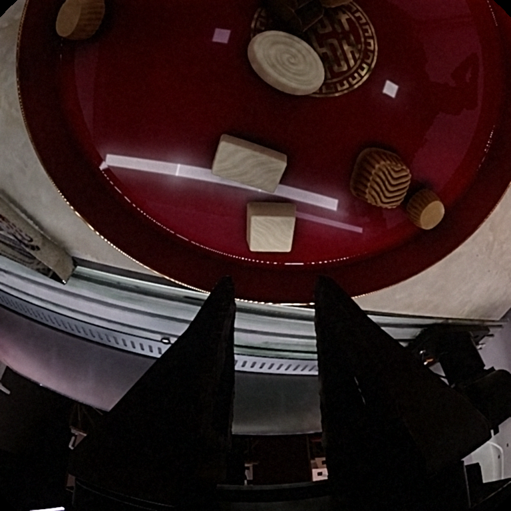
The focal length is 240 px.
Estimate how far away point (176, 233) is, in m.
0.145
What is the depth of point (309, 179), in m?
0.125
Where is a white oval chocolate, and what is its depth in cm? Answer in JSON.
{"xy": [293, 71], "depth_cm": 8.0}
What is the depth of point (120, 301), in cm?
19.2
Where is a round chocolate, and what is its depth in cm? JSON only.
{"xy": [422, 211], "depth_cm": 11.6}
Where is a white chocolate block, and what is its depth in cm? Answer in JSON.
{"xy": [266, 221], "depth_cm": 12.7}
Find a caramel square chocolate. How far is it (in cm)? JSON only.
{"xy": [388, 181], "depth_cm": 10.5}
